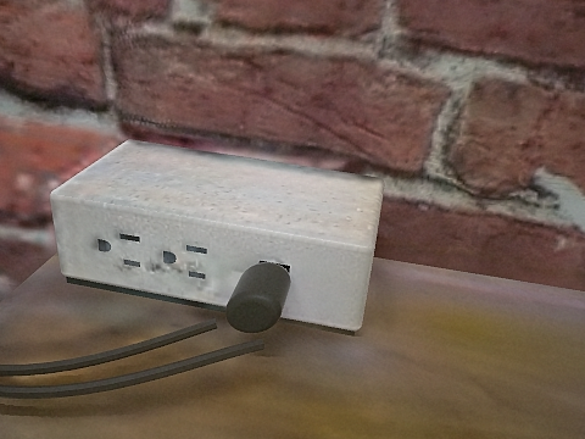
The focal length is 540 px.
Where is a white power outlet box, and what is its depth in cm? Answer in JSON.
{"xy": [190, 223], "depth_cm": 22.1}
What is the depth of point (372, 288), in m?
0.266
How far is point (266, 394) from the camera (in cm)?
20.2
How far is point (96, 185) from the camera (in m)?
0.236
